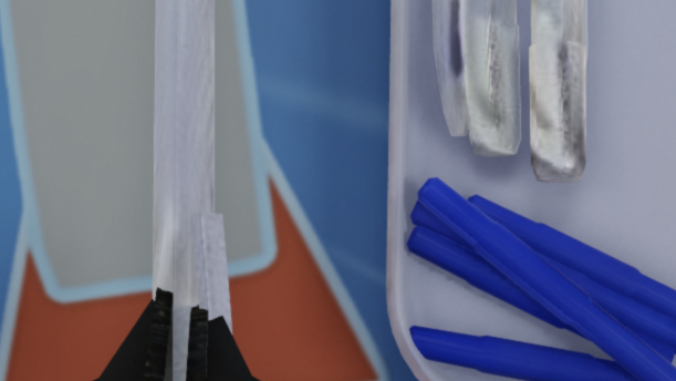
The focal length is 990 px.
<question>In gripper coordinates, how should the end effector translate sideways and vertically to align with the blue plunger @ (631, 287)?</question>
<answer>Right by 84 mm, down by 13 mm.</answer>
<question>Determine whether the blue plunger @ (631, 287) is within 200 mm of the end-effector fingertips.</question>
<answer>Yes.</answer>
